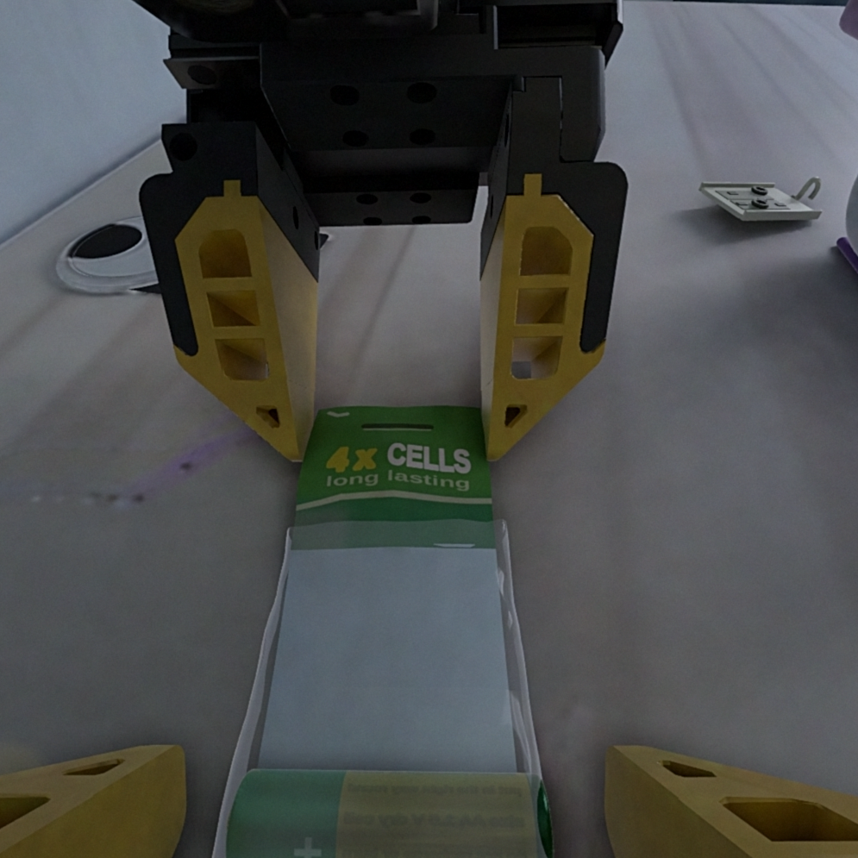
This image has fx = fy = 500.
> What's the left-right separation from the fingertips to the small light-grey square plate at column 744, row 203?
right: 5.8 inches
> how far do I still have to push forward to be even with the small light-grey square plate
about 6.1 inches
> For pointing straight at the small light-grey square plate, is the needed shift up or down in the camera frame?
up
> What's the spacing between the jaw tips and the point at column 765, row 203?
about 10.3 inches
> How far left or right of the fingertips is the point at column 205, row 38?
left: 1.2 inches
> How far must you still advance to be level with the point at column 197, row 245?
about 1.5 inches
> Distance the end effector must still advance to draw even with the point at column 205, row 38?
about 0.4 inches
